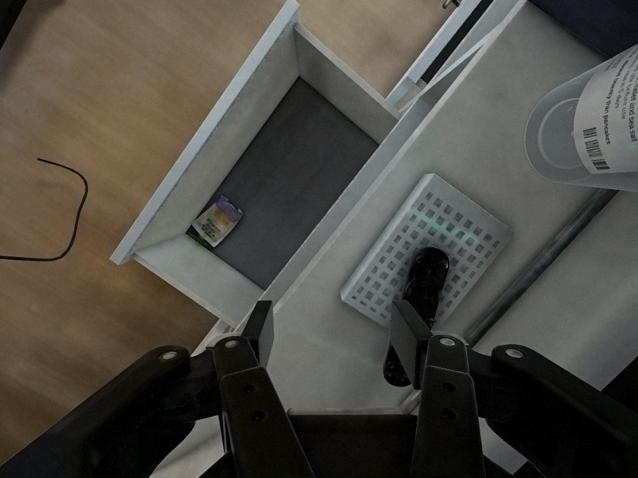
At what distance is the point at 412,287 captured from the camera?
0.230m

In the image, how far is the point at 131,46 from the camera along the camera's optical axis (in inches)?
29.76

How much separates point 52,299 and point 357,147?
0.993m

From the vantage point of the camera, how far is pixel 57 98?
77.4cm

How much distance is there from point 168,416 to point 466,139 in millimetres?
271

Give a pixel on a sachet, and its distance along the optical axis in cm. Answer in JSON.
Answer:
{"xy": [223, 215], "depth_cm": 70.4}

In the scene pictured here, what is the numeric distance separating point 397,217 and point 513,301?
133 millimetres

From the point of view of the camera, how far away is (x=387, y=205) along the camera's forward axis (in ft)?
0.840

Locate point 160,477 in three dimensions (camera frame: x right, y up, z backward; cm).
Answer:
(-15.7, -23.6, -28.8)

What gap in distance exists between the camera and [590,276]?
0.272 metres

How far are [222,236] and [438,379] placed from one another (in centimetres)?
70.5

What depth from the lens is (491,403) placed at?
0.299 feet

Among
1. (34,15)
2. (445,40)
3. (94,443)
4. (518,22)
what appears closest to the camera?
(94,443)

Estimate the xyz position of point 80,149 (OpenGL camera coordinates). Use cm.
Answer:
(-65.3, 24.7, -79.9)

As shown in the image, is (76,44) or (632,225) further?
(76,44)

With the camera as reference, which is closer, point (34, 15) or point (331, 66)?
point (331, 66)

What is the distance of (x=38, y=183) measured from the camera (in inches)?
32.04

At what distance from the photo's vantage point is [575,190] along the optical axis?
257mm
